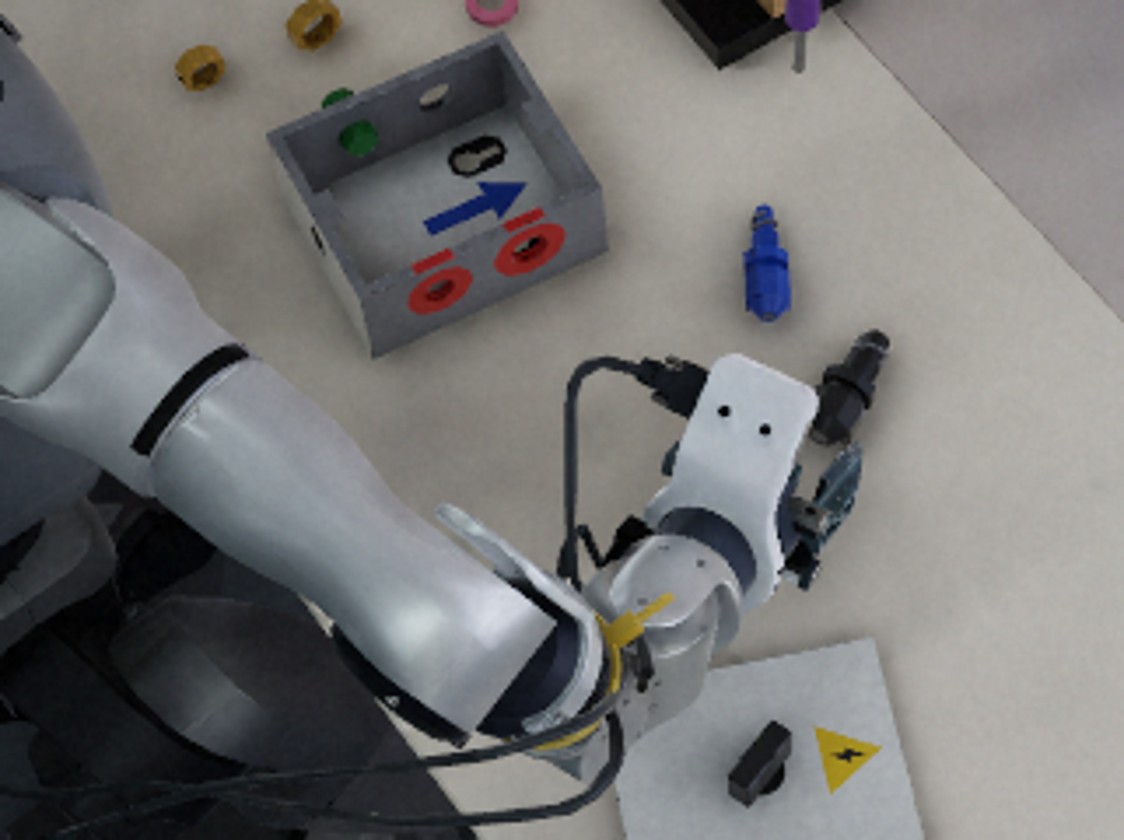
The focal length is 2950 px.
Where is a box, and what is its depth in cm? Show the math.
Pixel: (358, 218)
Edges: (311, 250), (567, 132)
Size in pixels = sqrt((567 - 311)^2 + (250 - 132)^2) = 282 px
Real size: about 13.7 cm
Distance from the camera = focal length * real size / size in pixels = 2950 * 13.7 / 282 = 143.3 cm
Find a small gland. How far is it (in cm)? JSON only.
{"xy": [765, 253], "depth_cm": 144.5}
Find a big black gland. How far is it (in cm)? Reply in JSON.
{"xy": [835, 397], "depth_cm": 140.1}
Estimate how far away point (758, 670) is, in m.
1.342
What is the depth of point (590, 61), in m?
1.527
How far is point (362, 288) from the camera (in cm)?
138.7
